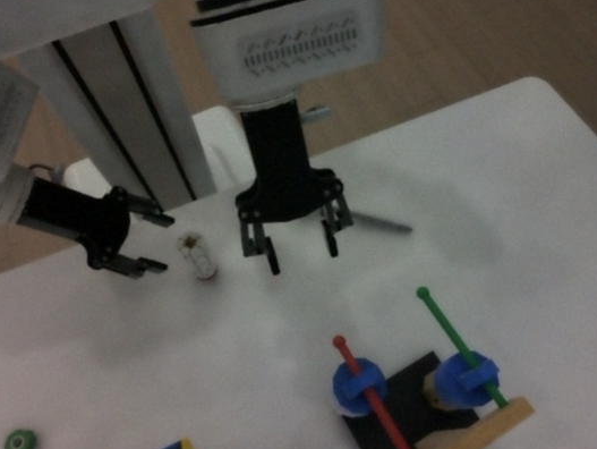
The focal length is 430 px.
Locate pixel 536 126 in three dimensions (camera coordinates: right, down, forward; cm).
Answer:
(36.2, -14.9, 66.1)

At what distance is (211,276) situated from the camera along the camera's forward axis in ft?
1.80

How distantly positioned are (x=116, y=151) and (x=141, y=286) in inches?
12.48

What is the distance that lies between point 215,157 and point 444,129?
0.64 metres

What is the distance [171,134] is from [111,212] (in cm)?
37.6

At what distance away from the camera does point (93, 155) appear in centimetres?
75.3

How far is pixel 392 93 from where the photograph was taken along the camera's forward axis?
1675 millimetres

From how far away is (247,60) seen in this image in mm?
214

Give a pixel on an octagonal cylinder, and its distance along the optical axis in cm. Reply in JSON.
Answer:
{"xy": [204, 259], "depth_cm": 50.4}

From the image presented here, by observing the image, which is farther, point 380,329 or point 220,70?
point 380,329

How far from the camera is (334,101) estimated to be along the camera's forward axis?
65.40 inches

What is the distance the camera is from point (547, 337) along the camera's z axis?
515 millimetres

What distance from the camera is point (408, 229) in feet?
1.89

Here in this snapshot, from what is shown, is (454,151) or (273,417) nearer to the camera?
(273,417)

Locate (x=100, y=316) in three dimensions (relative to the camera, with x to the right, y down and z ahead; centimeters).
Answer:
(-24.6, 11.5, 53.7)

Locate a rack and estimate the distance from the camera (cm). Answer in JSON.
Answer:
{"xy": [408, 443], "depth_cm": 45.4}

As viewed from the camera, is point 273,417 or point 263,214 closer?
point 263,214

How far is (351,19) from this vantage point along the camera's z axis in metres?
0.21

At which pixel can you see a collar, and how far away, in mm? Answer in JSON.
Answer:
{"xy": [30, 439], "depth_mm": 464}

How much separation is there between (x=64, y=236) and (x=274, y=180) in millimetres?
236
